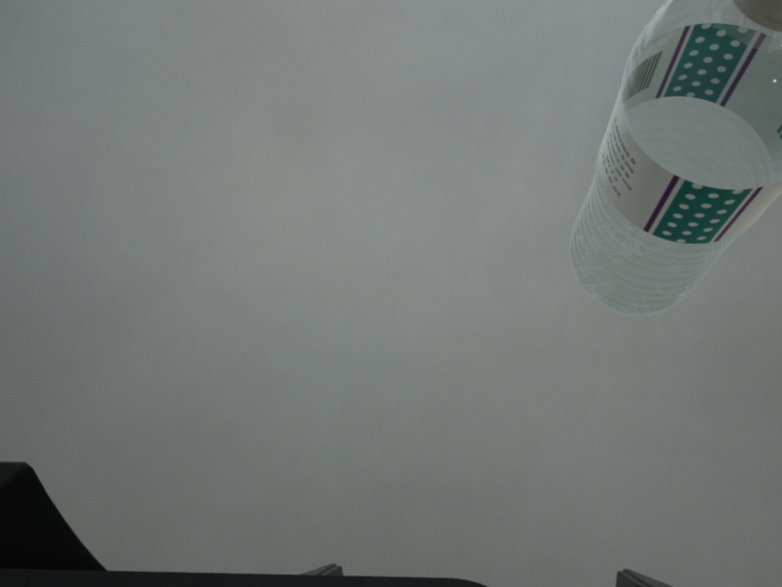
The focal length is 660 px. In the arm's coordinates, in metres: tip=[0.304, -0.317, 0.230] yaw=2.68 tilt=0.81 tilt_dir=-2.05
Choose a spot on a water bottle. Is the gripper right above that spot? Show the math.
Water bottle: at (710, 155)
Where the gripper would land: (475, 558)
Error right in the image ≈ 0.068 m
Error up in the image ≈ 0.111 m
Image right, in the arm's axes = (cos(yaw), sin(yaw)) = (cos(2.68), sin(2.68)) = (-0.895, 0.445)
Image up, in the arm's axes = (-sin(yaw), cos(yaw)) = (-0.445, -0.895)
Move = error right · image right + error up · image up = 0.068 · (-0.895, 0.445) + 0.111 · (-0.445, -0.895) = (-0.110, -0.069) m
New position = tip + move = (0.304, -0.317) + (-0.110, -0.069) = (0.194, -0.386) m
Distance to move = √((-0.110)² + (-0.069)²) = 0.130 m
Lined up (within 0.02 m)? 0.130 ≥ 0.02, so no
